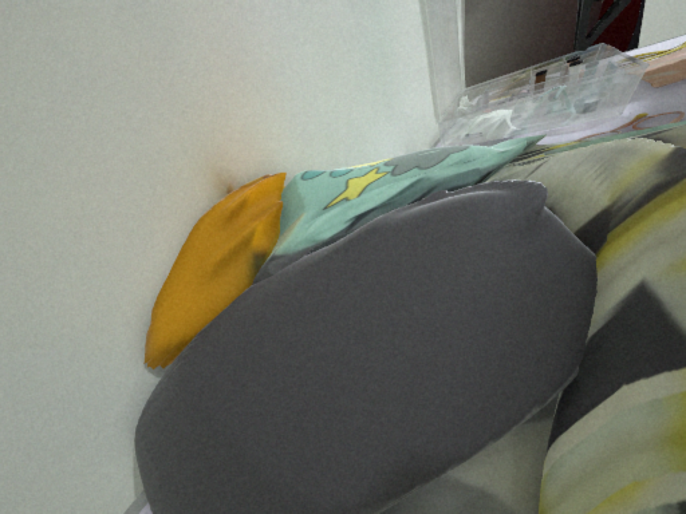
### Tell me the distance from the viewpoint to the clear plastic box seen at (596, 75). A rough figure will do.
~31cm.

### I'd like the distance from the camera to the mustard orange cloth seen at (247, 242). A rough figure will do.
~17cm.

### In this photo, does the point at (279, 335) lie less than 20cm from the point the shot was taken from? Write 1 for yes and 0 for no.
1

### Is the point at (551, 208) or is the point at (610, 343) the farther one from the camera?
The point at (551, 208).

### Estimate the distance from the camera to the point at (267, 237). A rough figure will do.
~19cm.

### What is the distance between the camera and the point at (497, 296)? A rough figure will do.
~8cm.

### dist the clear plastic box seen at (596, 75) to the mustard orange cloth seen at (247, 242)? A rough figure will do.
~54cm.

